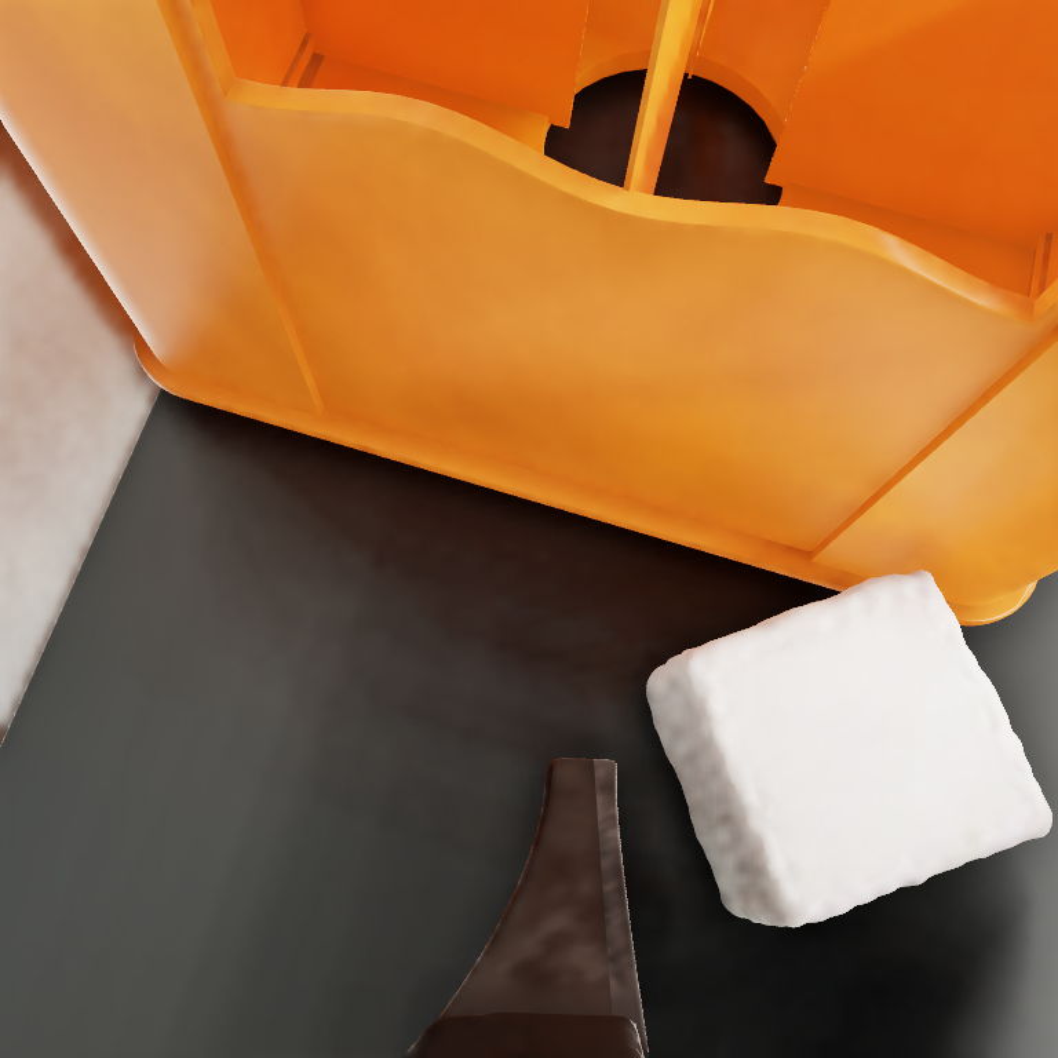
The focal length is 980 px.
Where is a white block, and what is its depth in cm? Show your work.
Location: (889, 700)
Edge pixels: (688, 811), (995, 692)
Size in pixels = √((995 − 688)² + (811 − 692)²) = 329 px
Actual size ≈ 3.9 cm
Distance from the camera = focal length × actual size / size in pixels = 980 × 3.9 / 329 = 11.6 cm
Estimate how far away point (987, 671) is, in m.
0.139
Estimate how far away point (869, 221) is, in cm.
15.7
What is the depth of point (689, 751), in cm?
12.0
